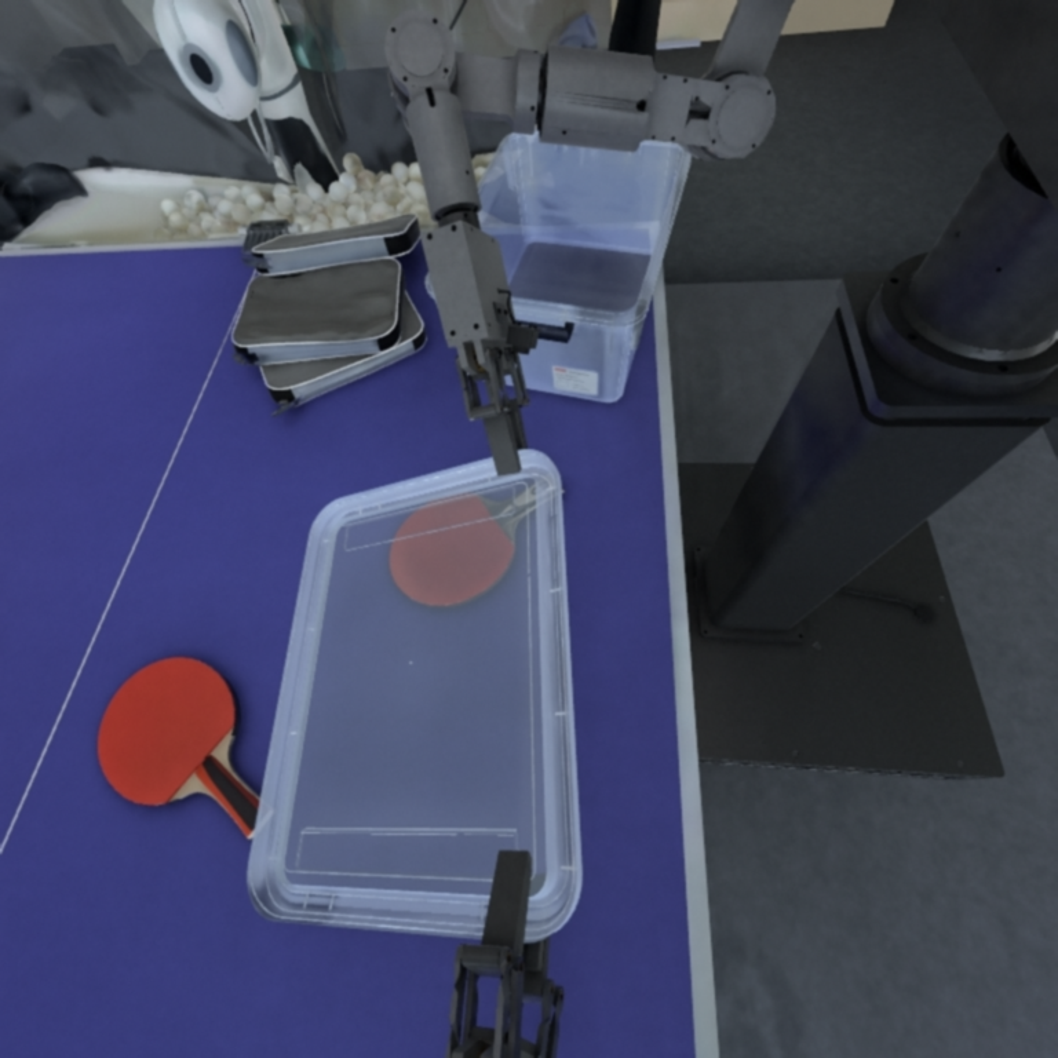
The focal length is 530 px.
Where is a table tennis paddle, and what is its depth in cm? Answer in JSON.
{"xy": [174, 745], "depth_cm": 60.4}
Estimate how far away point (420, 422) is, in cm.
80.6
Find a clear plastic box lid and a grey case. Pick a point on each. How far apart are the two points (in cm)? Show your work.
Clear plastic box lid: pixel (473, 736), depth ≈ 42.5 cm
Grey case: pixel (332, 303), depth ≈ 86.3 cm
Offset across the image ≈ 60.3 cm
Depth offset = 86.3 − 42.5 = 43.8 cm
Straight-line distance = √(offset across the image² + depth offset²) = √(60.3² + 43.8²) = 74.5 cm
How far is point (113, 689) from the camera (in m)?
0.658
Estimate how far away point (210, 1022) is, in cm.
50.0
